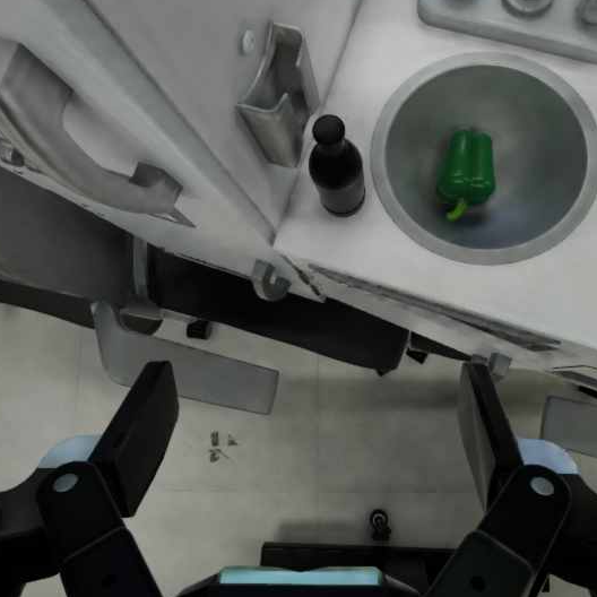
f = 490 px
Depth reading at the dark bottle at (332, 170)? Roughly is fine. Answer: Maybe 11 in.
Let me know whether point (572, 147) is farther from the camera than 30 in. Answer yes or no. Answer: No.
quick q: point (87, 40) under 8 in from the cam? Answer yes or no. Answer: Yes.
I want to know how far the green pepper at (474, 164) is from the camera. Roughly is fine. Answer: Roughly 14 in.
